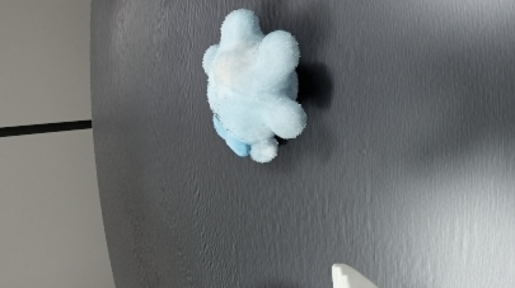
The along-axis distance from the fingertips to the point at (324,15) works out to 3.2 inches.
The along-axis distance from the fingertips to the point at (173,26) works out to 7.9 inches.
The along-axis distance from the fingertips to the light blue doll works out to 2.2 inches.
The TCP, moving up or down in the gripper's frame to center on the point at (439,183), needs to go 1.2 inches up.
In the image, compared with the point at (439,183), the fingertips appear lower.
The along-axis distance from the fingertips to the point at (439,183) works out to 1.2 inches.
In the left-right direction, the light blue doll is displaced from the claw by 0.9 inches to the left.
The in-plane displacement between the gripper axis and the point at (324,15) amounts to 0.7 inches to the right and 4.9 inches up.
